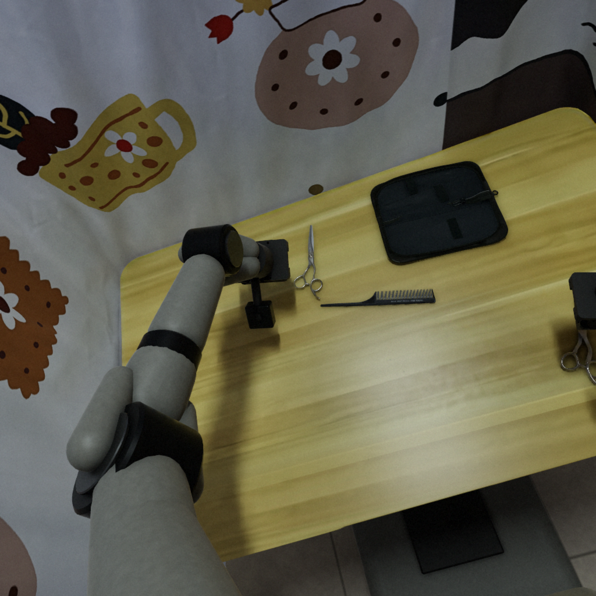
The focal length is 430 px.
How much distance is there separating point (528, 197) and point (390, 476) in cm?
54.8

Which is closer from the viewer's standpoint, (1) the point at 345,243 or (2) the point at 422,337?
(2) the point at 422,337

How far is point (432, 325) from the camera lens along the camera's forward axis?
0.717 m

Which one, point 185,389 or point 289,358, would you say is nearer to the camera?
point 185,389

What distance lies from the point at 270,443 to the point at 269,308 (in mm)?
219

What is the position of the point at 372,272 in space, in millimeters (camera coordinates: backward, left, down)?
(-786, -136, -47)

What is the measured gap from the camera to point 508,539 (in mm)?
1017

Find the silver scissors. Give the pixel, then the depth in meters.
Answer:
(311, 258), 0.821 meters

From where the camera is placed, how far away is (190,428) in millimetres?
364

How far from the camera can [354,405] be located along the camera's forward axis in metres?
0.689

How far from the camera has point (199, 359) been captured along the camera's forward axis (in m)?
0.447

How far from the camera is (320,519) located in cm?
62.9

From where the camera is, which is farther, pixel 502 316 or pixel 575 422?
pixel 502 316

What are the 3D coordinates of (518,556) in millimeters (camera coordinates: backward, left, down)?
(-999, -515, 603)

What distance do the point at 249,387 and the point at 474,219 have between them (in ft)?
1.650

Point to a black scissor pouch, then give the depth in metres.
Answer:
(412, 221), 0.803 metres

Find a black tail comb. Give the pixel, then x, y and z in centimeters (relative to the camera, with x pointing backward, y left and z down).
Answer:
[388, 302], at (-74.8, -15.8, 0.8)

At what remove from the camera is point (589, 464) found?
1.207m

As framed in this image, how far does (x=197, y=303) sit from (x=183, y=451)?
0.173 metres

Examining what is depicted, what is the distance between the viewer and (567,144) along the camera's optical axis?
0.810m
